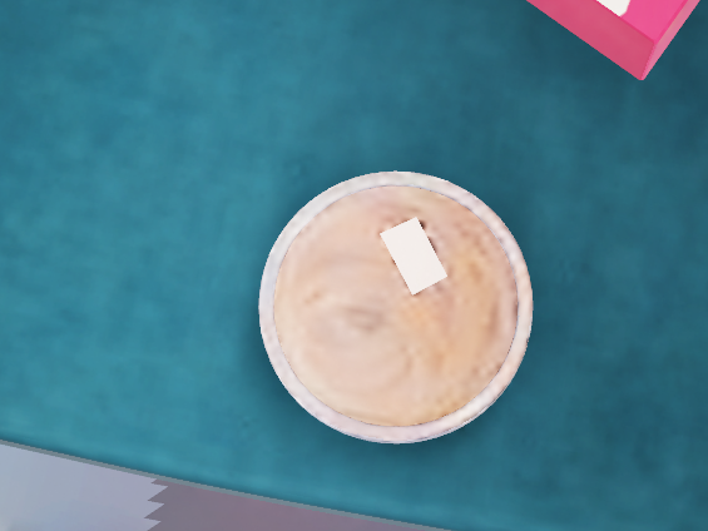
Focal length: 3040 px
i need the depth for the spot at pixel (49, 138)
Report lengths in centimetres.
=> 104.1 centimeters
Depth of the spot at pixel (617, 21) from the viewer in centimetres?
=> 90.7 centimeters
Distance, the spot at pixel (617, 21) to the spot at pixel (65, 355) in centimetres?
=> 23.7 centimeters
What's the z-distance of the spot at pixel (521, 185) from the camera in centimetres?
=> 103.4 centimeters
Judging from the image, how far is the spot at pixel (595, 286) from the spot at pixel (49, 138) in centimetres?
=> 19.3 centimeters
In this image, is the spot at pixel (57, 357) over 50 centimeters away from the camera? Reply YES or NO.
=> YES
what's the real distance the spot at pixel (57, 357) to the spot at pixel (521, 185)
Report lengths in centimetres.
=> 16.8 centimeters
